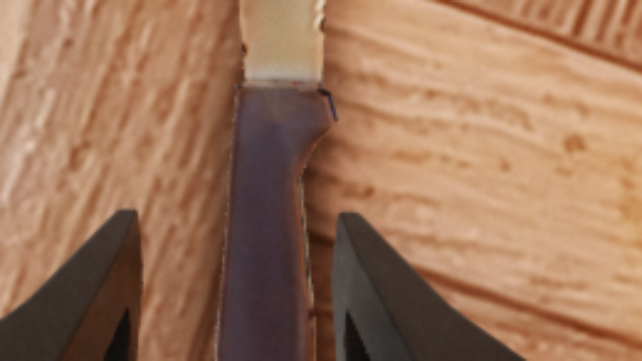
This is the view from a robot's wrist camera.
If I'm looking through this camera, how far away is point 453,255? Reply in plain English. The camera's distance to point 453,255 comes out to 16.0 cm.
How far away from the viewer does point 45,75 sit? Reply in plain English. The range from the camera to point 45,75 is 14.7 cm.
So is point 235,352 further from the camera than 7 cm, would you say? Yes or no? yes
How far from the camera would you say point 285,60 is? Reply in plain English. Along the camera's viewing axis, point 285,60 is 14.6 cm out.
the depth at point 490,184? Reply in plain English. In this image, the depth of point 490,184 is roughly 15.9 cm.
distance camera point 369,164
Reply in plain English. The estimated depth of point 369,164 from the camera is 15.6 cm.
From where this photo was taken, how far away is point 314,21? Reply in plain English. The camera depth at point 314,21 is 14.6 cm.
